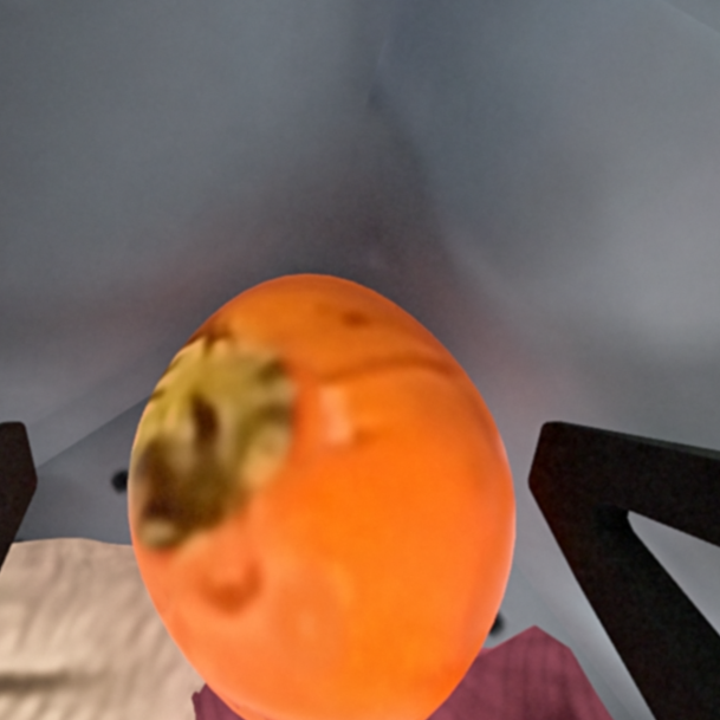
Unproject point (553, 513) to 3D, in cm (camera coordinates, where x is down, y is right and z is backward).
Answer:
(2.6, 3.1, -8.3)

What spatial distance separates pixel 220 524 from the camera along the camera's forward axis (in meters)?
0.06

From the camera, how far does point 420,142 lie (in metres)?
0.08

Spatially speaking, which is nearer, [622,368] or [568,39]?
[568,39]

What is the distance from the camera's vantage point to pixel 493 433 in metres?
0.08

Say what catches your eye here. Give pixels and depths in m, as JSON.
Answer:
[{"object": "orange persimmon", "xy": [316, 399], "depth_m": 0.071}]

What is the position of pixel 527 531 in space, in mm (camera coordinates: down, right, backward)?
(45, 40, -126)

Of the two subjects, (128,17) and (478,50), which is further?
(478,50)

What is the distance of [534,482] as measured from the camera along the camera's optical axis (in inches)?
3.47

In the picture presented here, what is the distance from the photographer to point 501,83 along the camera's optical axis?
0.228 ft

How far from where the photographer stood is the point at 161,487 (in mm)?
63

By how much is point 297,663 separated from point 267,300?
5.8 centimetres

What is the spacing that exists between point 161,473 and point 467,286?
0.235 feet

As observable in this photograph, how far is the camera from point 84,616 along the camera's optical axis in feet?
0.27

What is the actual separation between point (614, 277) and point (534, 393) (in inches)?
1.23

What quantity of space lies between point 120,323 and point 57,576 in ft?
0.20

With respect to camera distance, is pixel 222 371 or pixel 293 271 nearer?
pixel 222 371

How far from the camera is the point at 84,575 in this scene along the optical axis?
3.37 inches
